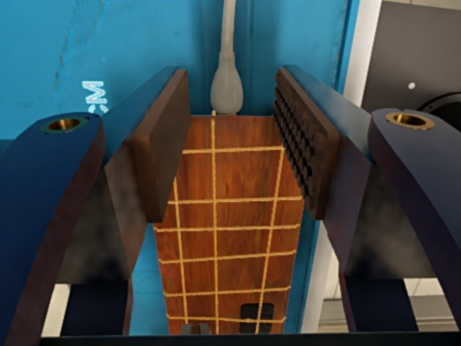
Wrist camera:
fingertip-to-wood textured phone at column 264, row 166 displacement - right 16 millimetres, down 38 millimetres and forward 15 millimetres
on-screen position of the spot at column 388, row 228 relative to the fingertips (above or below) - below
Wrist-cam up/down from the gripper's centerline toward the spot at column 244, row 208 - down
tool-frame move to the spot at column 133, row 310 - left 66 millimetres, down 161 millimetres and forward 26 millimetres
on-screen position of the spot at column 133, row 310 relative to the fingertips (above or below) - below
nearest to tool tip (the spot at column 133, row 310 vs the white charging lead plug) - the white charging lead plug
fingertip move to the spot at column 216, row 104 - left 6 millimetres, down 8 millimetres and forward 16 millimetres
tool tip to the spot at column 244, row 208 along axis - 15 millimetres
